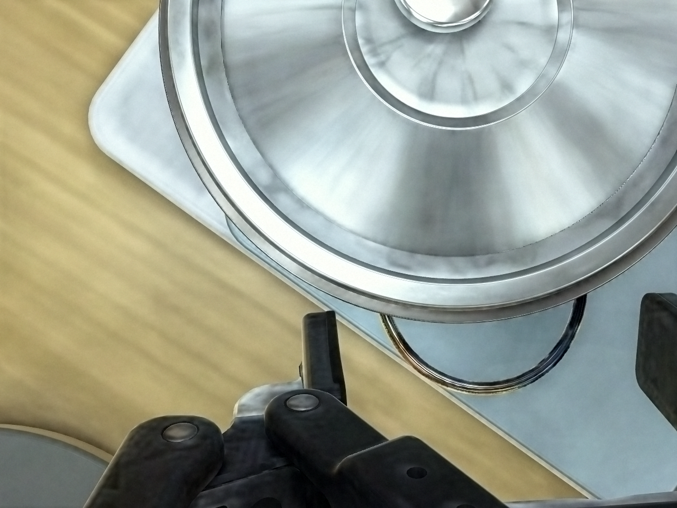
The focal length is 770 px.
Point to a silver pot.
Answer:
[538, 371]

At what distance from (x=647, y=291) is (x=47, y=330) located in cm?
17.9

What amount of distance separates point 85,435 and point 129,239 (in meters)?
0.062

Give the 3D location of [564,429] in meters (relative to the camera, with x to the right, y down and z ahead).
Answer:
(0.063, 0.049, 0.214)

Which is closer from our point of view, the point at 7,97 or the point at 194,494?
the point at 194,494

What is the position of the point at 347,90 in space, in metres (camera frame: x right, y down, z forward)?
(0.002, -0.033, 0.155)

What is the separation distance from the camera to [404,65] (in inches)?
6.16

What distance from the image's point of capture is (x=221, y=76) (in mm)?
159

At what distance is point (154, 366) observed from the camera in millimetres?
238

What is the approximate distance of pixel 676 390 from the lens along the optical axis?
0.494 ft

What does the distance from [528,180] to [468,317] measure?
1.21 inches

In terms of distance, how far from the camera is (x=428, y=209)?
157 millimetres

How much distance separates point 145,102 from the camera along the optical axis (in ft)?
0.738

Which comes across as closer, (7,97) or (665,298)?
(665,298)

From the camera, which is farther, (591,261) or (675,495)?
(591,261)

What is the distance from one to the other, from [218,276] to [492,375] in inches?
3.49

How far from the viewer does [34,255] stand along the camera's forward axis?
24.0cm

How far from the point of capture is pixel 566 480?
22.3cm
